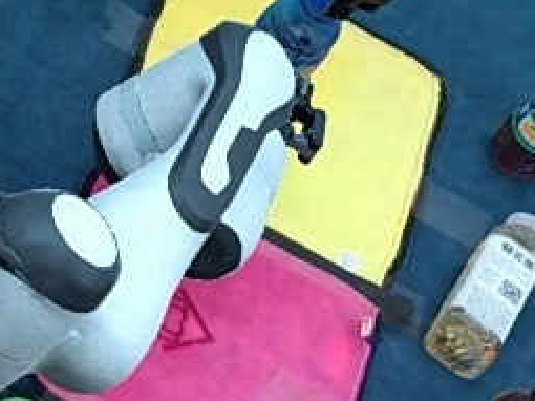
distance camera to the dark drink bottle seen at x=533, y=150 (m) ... 4.8
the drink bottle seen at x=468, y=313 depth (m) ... 4.6
